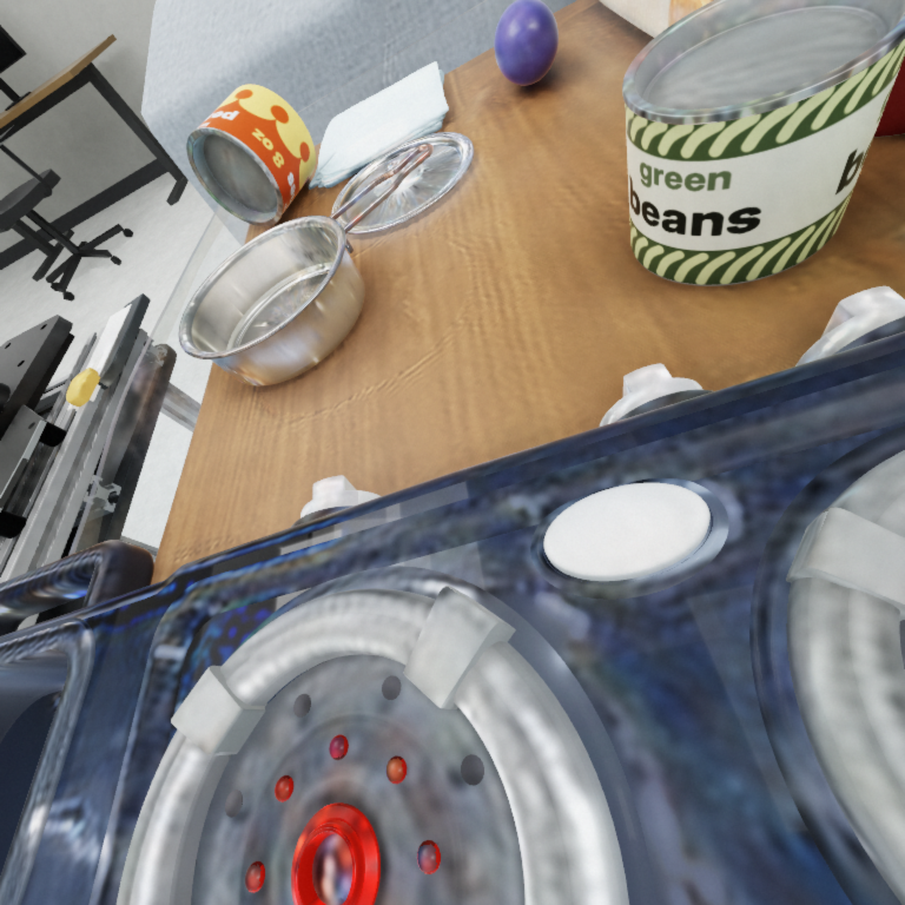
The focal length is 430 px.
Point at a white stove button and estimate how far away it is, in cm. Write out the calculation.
Position in the image: (602, 552)
Endpoints: (545, 552), (709, 511)
Size in pixels = √((709 − 545)² + (552 − 511)²) = 169 px
True size ≈ 2.9 cm
Distance = focal length × true size / size in pixels = 430 × 2.9 / 169 = 7.4 cm
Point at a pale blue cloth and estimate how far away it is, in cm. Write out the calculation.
Position in the image: (352, 150)
Endpoints: (318, 159), (443, 93)
Size in pixels = √((443 − 318)² + (159 − 93)²) = 141 px
True size ≈ 10.6 cm
Distance = focal length × true size / size in pixels = 430 × 10.6 / 141 = 32.3 cm
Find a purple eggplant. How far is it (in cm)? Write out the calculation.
Position in the image: (533, 19)
Endpoints: (494, 43), (558, 43)
Size in pixels = 558 − 494 = 64 px
True size ≈ 3.9 cm
Distance = focal length × true size / size in pixels = 430 × 3.9 / 64 = 26.2 cm
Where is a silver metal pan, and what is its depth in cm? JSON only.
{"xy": [292, 294], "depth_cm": 25.7}
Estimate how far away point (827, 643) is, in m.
0.057
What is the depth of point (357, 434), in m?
0.180
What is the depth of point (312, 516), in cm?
11.9
